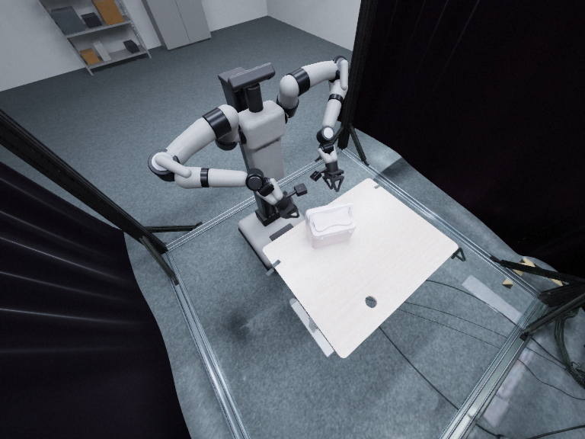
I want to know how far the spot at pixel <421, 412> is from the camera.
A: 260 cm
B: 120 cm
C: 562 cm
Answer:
B: 120 cm
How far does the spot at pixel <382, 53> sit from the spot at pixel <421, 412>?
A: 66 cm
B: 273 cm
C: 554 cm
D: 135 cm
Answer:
B: 273 cm
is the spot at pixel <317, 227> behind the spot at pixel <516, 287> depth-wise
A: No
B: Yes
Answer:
A: No
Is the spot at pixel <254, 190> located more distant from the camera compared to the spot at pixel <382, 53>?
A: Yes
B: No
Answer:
B: No
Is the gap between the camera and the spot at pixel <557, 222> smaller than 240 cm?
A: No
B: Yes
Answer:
B: Yes
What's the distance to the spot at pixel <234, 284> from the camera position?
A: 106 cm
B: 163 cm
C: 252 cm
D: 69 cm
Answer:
B: 163 cm
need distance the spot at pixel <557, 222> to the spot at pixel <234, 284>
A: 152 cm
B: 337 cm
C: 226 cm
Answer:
C: 226 cm
